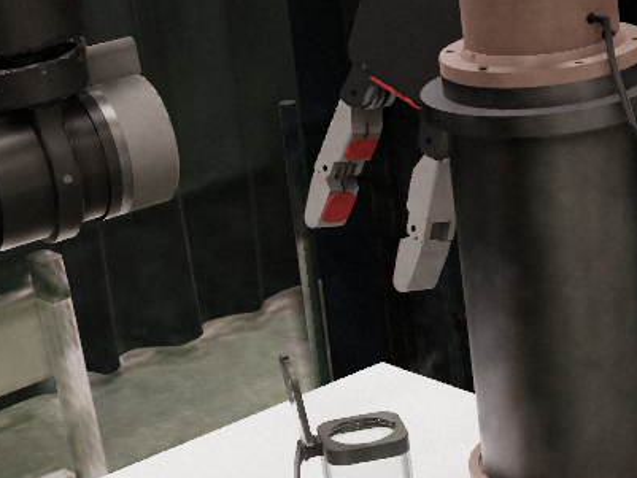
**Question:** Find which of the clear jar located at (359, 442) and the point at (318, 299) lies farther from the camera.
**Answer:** point at (318, 299)

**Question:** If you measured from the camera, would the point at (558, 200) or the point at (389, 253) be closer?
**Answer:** point at (558, 200)

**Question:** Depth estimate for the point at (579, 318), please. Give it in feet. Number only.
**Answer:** 4.9

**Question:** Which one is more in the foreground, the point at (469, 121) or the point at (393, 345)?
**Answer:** point at (469, 121)

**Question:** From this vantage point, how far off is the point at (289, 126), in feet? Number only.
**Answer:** 11.6

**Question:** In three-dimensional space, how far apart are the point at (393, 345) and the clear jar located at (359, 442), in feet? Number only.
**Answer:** 4.1

